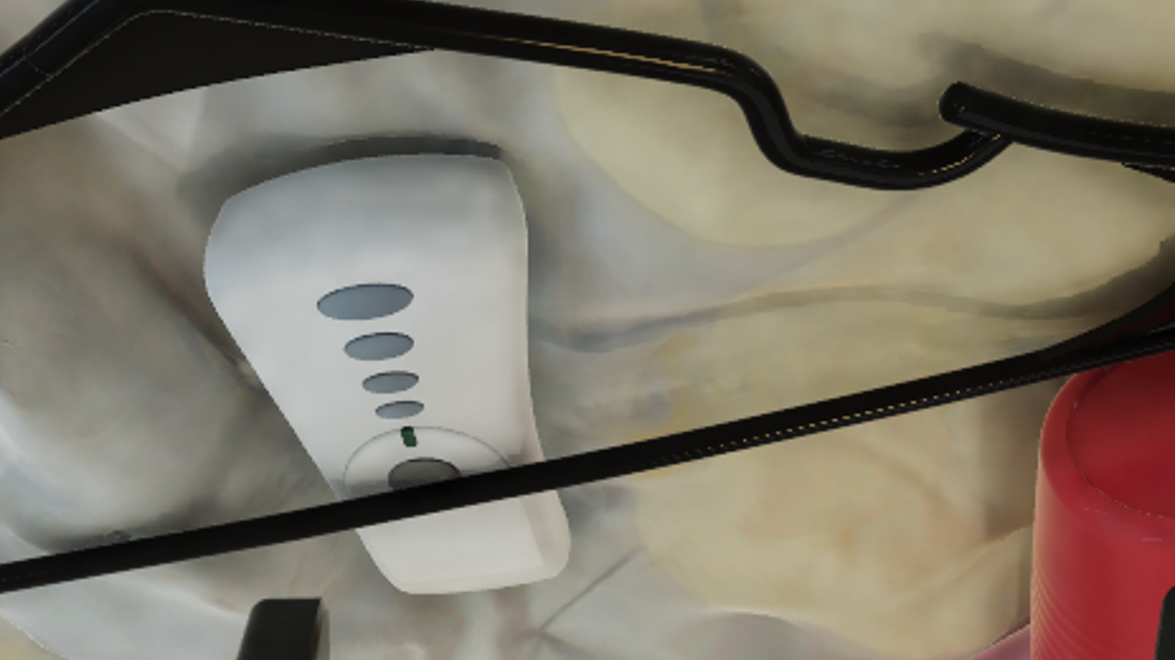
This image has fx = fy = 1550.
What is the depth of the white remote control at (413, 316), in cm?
29.6
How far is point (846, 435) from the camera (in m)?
0.35
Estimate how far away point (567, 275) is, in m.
0.32
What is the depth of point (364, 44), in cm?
23.3
